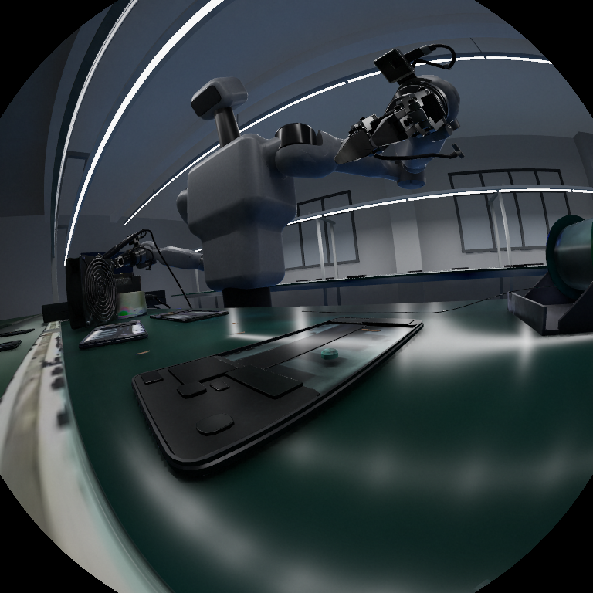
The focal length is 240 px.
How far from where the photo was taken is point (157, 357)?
13.3 centimetres

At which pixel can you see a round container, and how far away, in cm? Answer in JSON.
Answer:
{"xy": [137, 308], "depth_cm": 42.1}

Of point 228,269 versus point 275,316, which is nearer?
point 275,316

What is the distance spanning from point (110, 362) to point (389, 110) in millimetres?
335

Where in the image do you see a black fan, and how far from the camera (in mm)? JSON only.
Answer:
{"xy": [95, 279], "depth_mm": 314}

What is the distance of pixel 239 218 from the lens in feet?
1.656

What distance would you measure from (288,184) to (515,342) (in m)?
0.584

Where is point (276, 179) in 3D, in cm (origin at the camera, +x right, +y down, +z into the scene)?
(-4.9, -27.8, 51.9)

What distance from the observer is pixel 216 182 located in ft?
1.687

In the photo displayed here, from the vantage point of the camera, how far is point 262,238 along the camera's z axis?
1.774ft

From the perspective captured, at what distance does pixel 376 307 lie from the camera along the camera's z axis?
0.873 feet

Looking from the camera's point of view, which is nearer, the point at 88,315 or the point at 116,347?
the point at 116,347

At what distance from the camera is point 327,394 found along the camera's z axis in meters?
0.068

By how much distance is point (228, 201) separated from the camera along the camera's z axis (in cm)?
49.5

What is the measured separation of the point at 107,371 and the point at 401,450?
14.7 centimetres

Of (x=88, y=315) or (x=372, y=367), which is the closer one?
(x=372, y=367)

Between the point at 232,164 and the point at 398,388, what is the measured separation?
559 millimetres

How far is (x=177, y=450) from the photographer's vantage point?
0.041m

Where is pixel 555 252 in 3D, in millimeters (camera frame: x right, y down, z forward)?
(214, -36, 110)
